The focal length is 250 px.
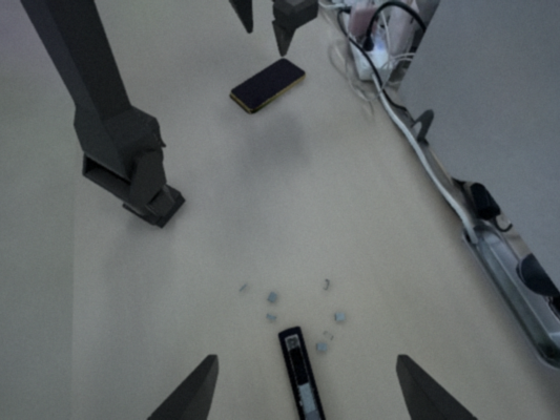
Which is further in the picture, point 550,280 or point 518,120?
point 550,280

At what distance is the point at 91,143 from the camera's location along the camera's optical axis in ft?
0.968

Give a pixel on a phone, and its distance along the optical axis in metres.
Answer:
(272, 87), 0.526 metres

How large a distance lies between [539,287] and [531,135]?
0.738 ft

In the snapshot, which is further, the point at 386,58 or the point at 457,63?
the point at 386,58

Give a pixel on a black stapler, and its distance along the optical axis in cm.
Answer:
(291,348), 32.1 cm

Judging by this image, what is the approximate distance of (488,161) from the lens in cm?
34.5

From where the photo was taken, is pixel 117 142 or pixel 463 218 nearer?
pixel 117 142

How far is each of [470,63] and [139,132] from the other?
17.33 inches

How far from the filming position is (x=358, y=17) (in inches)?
20.58

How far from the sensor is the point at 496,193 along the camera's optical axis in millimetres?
345

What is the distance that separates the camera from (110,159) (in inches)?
11.57

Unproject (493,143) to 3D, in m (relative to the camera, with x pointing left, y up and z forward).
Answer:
(-0.299, 0.093, 0.330)

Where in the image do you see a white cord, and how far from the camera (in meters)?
[419, 153], 0.456 meters

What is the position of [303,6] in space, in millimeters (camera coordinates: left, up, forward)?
(-34, 284, 349)

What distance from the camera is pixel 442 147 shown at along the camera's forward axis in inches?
16.50

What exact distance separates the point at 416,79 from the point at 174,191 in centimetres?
46.2

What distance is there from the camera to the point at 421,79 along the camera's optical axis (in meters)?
0.425

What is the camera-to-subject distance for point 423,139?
0.459 m

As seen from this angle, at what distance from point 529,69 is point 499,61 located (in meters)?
0.039
